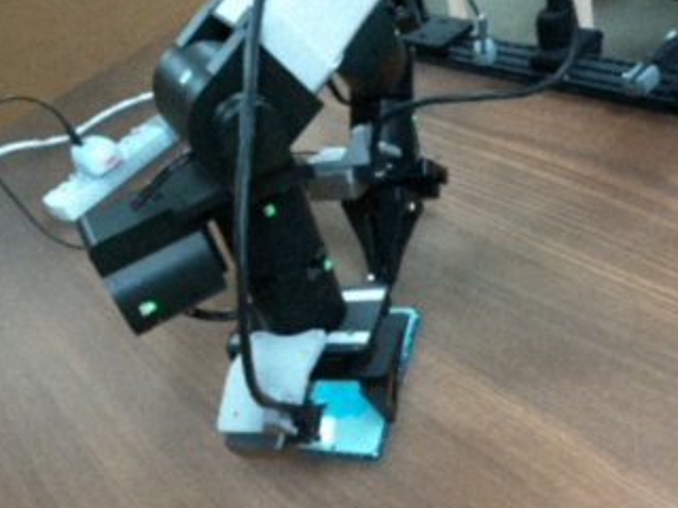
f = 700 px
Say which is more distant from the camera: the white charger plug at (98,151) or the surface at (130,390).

the white charger plug at (98,151)

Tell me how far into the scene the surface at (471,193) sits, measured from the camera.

about 69.5 cm

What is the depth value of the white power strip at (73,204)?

about 88.5 cm

